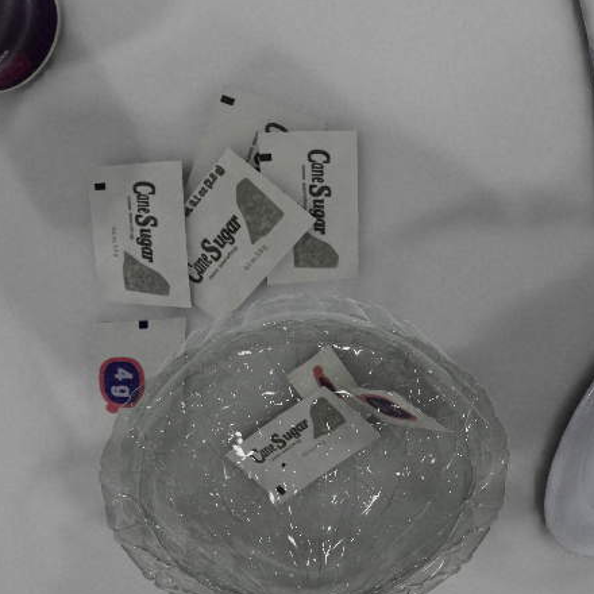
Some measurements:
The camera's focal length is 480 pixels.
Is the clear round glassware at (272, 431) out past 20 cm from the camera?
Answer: No
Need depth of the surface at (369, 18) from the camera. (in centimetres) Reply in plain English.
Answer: 15.5 cm, roughly.
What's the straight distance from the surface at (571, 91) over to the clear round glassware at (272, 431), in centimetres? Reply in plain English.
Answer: Roughly 17.6 cm.
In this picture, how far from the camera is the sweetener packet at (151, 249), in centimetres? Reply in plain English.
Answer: 17.2 cm or so.
